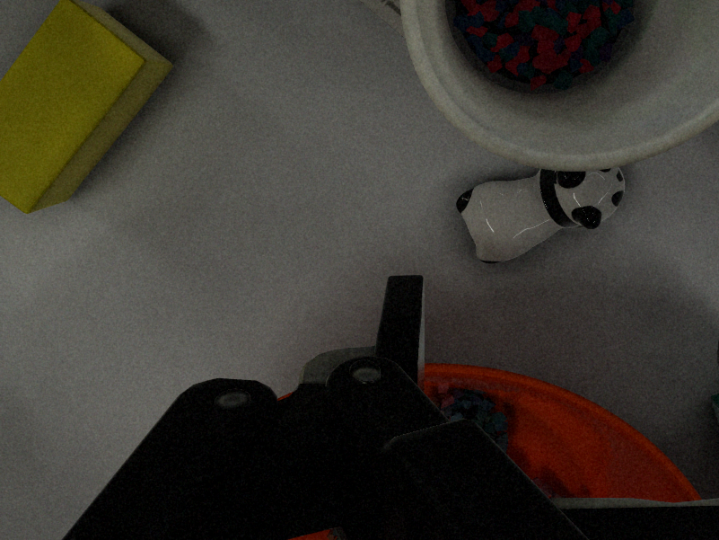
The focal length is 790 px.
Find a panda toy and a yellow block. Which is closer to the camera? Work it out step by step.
Panda toy: at (488, 221), depth: about 25.4 cm
Yellow block: at (66, 85), depth: about 23.0 cm
Comparison: 23.0 < 25.4
Answer: yellow block
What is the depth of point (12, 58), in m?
0.256
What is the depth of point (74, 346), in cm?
26.9
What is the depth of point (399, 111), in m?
0.262
